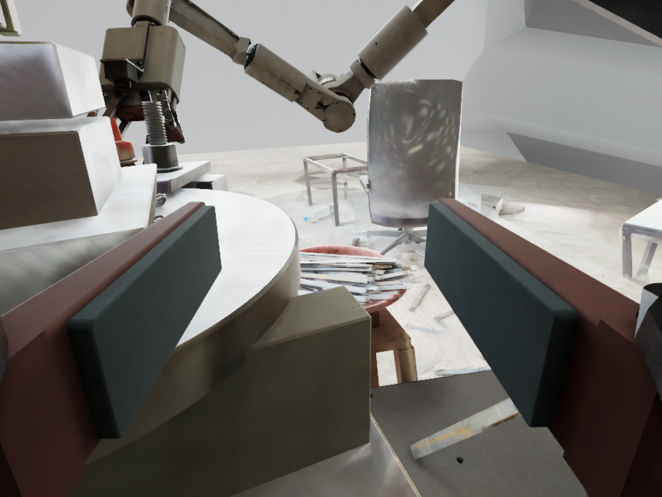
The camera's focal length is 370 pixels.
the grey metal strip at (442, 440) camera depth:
56.6 cm
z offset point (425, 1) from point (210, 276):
52.2 cm
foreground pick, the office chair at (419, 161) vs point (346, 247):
point (346, 247)
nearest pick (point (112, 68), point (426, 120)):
point (112, 68)
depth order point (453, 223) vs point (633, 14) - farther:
point (633, 14)
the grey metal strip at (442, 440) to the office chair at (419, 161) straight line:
132.6 cm
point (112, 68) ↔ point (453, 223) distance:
42.8 cm
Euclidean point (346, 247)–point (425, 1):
61.0 cm
